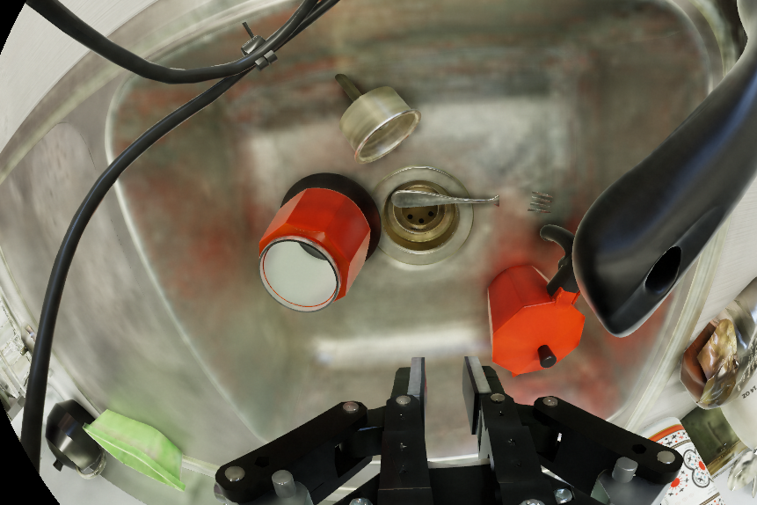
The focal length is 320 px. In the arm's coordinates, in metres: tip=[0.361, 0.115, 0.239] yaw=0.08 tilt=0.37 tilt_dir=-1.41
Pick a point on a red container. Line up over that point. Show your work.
Red container: pixel (309, 269)
Spot straight below the gripper: (427, 207)
Error right in the image ≈ -0.124 m
Error up in the image ≈ -0.038 m
Image right, in the arm's axes = (cos(yaw), sin(yaw)) = (cos(0.08), sin(0.08)) = (0.997, 0.080)
Image up, in the arm's axes = (-sin(yaw), cos(yaw)) = (-0.080, 0.997)
Move = error right × image right + error up × image up = -0.124 × (0.997, 0.080) + (-0.038) × (-0.080, 0.997) = (-0.121, -0.048) m
Target = tip + move = (0.361, 0.115) + (-0.121, -0.048) = (0.240, 0.067) m
Distance to move = √((-0.121)² + (-0.048)²) = 0.130 m
Lined up before moving (within 0.02 m)? 0.130 ≥ 0.02, so no
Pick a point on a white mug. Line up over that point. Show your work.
White mug: pixel (731, 414)
Spot straight below the gripper: (427, 207)
Error right in the image ≈ 0.310 m
Error up in the image ≈ -0.125 m
Image right, in the arm's axes = (cos(yaw), sin(yaw)) = (cos(0.08), sin(0.08)) = (0.997, 0.080)
Image up, in the arm's axes = (-sin(yaw), cos(yaw)) = (-0.080, 0.997)
Move = error right × image right + error up × image up = 0.310 × (0.997, 0.080) + (-0.125) × (-0.080, 0.997) = (0.319, -0.100) m
Target = tip + move = (0.361, 0.115) + (0.319, -0.100) = (0.680, 0.015) m
Distance to move = √(0.319² + (-0.100)²) = 0.334 m
Lined up before moving (within 0.02 m)? 0.334 ≥ 0.02, so no
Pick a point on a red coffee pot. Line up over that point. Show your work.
Red coffee pot: pixel (523, 333)
Spot straight below the gripper: (427, 207)
Error right in the image ≈ 0.088 m
Error up in the image ≈ -0.081 m
Image right, in the arm's axes = (cos(yaw), sin(yaw)) = (cos(0.08), sin(0.08)) = (0.997, 0.080)
Image up, in the arm's axes = (-sin(yaw), cos(yaw)) = (-0.080, 0.997)
Move = error right × image right + error up × image up = 0.088 × (0.997, 0.080) + (-0.081) × (-0.080, 0.997) = (0.094, -0.074) m
Target = tip + move = (0.361, 0.115) + (0.094, -0.074) = (0.455, 0.041) m
Distance to move = √(0.094² + (-0.074)²) = 0.120 m
Lined up before moving (within 0.02 m)? 0.120 ≥ 0.02, so no
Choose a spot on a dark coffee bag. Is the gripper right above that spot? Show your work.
Dark coffee bag: pixel (745, 331)
Spot straight below the gripper: (427, 207)
Error right in the image ≈ 0.263 m
Error up in the image ≈ -0.021 m
Image right, in the arm's axes = (cos(yaw), sin(yaw)) = (cos(0.08), sin(0.08)) = (0.997, 0.080)
Image up, in the arm's axes = (-sin(yaw), cos(yaw)) = (-0.080, 0.997)
Move = error right × image right + error up × image up = 0.263 × (0.997, 0.080) + (-0.021) × (-0.080, 0.997) = (0.264, 0.000) m
Target = tip + move = (0.361, 0.115) + (0.264, 0.000) = (0.625, 0.115) m
Distance to move = √(0.264² + 0.000²) = 0.264 m
Lined up (within 0.02 m)? 0.264 ≥ 0.02, so no
